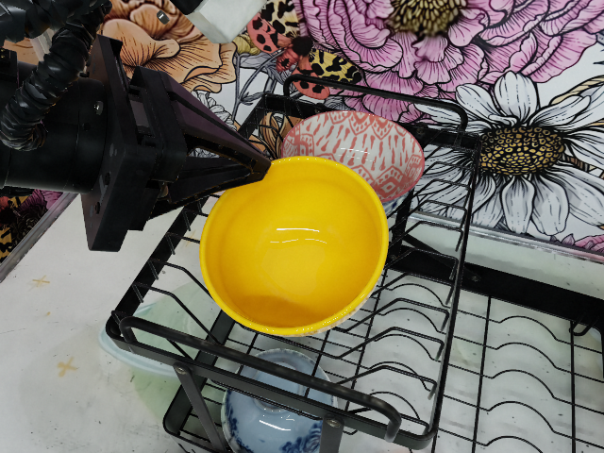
Camera distance of point (416, 33)? A rough figure will do.
Answer: 51 cm
Measured from the camera, is the black dish rack @ (478, 278) farther than the yellow bowl @ (314, 276)?
Answer: yes
Distance of point (221, 290) from the lens? A rough figure will do.
Answer: 28 cm
Which object has the greater depth, point (498, 96) or point (172, 148)?
Answer: point (498, 96)
